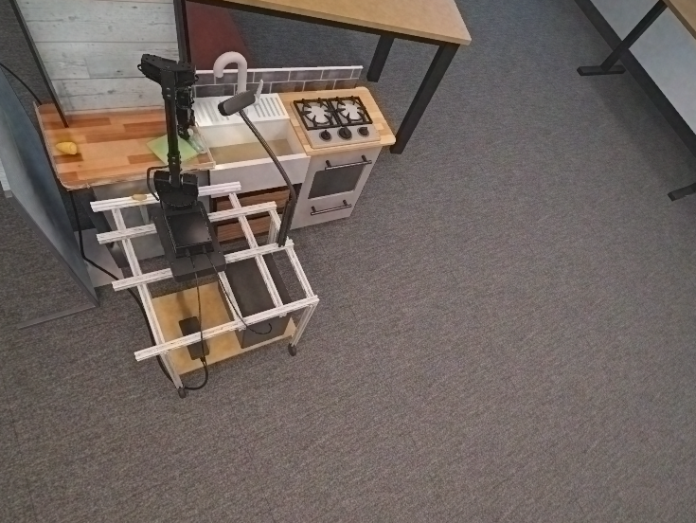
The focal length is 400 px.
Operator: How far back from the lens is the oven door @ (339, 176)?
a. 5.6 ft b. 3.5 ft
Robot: a
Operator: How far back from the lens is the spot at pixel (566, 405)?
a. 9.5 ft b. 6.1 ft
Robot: b
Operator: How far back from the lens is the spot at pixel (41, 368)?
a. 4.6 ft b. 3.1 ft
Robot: a
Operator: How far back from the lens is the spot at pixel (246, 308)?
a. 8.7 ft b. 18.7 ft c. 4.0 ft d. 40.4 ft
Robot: c
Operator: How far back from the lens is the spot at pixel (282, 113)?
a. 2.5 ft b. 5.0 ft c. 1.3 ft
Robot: b
